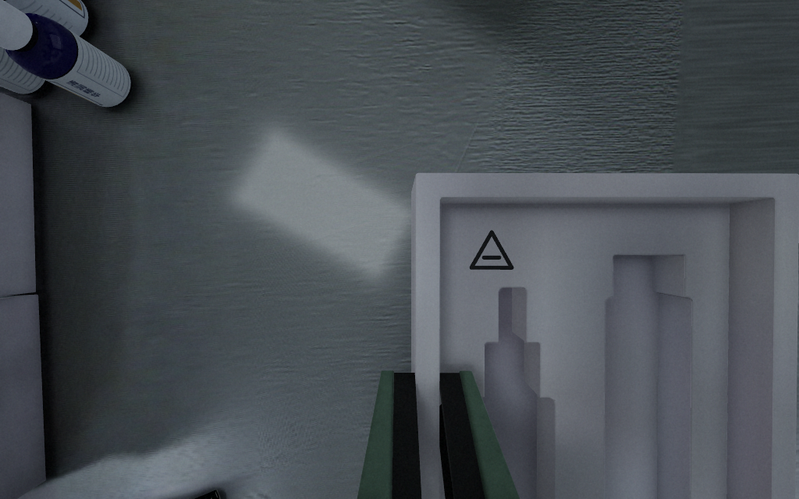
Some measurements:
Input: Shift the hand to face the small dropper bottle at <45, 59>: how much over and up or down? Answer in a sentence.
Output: The lateral and vertical move bringing the gripper in line with the small dropper bottle at <45, 59> is 20.5 cm to the left and 11.5 cm up.
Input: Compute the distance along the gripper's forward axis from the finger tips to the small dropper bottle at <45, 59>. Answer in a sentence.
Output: In the pointing direction, the distance still to close between the jaws and the small dropper bottle at <45, 59> is 13.0 cm.
